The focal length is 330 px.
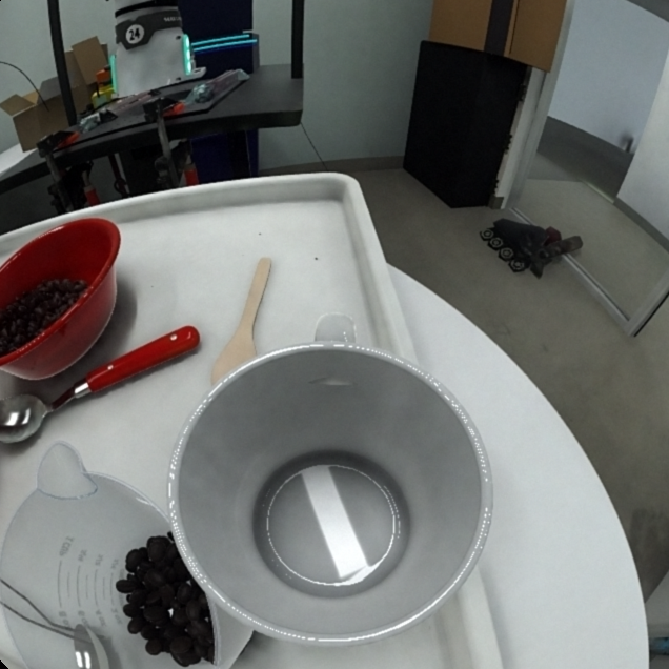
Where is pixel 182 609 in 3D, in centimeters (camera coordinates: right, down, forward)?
(-7.1, 12.3, 10.4)

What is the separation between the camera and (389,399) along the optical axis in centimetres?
10.7

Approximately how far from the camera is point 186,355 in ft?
0.687

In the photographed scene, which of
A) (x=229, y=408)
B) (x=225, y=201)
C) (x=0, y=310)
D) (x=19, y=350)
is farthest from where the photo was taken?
(x=225, y=201)

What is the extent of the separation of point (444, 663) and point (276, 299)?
249 millimetres

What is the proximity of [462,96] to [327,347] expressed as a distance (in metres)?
1.856

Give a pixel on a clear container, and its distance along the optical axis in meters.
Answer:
(84, 519), 0.090 meters

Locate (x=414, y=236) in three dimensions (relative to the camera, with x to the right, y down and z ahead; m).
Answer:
(0.396, -0.489, 1.577)

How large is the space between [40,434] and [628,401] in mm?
1612

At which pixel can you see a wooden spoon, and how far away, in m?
[231, 358], 0.206 m

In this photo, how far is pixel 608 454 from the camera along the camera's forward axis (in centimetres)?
83.3

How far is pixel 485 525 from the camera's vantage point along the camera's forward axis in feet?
0.207

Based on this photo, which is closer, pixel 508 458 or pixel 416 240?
pixel 508 458

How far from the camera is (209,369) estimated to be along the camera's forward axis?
203 mm

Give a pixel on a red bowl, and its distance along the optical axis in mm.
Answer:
[28,268], 218 mm

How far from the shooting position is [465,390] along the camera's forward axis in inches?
7.92

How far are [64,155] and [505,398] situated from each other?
628 millimetres

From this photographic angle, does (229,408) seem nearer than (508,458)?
Yes

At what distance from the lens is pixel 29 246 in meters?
0.214

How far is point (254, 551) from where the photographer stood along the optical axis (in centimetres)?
11.8
